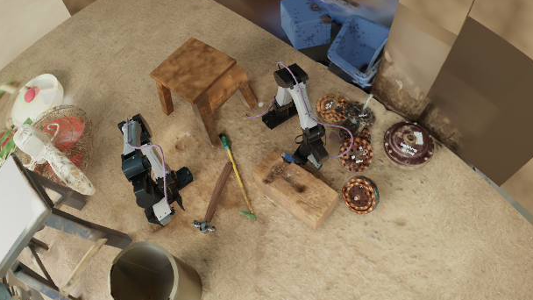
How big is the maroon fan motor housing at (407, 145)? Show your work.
Real size ≈ 25.1 cm
Endpoints: (389, 127), (426, 164)
Size in pixels = √((426 - 389)² + (164 - 127)²) = 52 px
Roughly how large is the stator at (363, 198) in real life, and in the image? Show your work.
Real size ≈ 16.3 cm
Endpoints: (348, 179), (373, 209)
Size in pixels = √((373 - 348)² + (209 - 179)²) = 39 px
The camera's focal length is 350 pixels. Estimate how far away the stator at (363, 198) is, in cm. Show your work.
Depth = focal length · real size / size in pixels = 350 · 16.3 / 39 = 146.3 cm
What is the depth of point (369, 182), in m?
1.396
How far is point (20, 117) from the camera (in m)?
1.601
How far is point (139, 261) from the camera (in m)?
1.226
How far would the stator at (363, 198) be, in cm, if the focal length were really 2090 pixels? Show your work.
Depth = focal length · real size / size in pixels = 2090 · 16.3 / 39 = 873.5 cm
